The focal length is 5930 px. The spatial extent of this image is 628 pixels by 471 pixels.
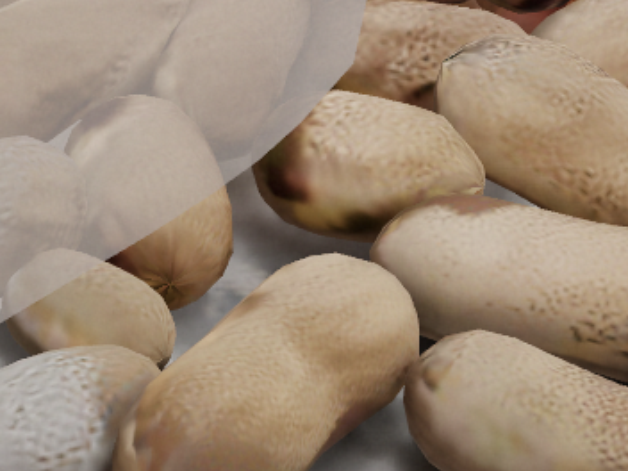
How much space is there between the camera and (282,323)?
59.5cm

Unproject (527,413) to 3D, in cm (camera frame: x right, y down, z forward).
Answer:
(2.1, 1.8, 59.4)

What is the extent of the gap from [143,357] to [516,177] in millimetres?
54

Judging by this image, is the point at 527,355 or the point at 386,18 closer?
the point at 527,355

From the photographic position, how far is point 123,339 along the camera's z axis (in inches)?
23.63

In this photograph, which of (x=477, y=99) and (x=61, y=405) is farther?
(x=477, y=99)

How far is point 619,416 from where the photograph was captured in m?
0.59

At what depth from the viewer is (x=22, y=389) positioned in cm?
58.5

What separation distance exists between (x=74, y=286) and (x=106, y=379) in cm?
1.9

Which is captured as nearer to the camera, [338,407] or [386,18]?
[338,407]

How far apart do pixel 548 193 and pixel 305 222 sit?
0.03m

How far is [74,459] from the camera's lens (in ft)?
1.92

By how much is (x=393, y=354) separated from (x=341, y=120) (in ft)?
0.11

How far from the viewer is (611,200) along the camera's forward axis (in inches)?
24.61

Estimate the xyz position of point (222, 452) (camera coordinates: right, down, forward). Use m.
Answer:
(-0.009, 0.021, 0.580)

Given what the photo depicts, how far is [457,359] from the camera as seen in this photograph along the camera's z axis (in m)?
0.60

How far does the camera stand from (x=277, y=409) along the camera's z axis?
1.922ft
